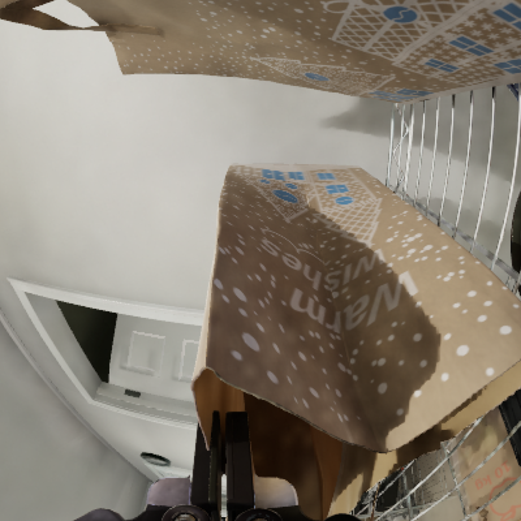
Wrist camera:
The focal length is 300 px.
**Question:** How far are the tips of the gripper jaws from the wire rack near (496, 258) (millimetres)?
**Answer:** 197 millimeters.

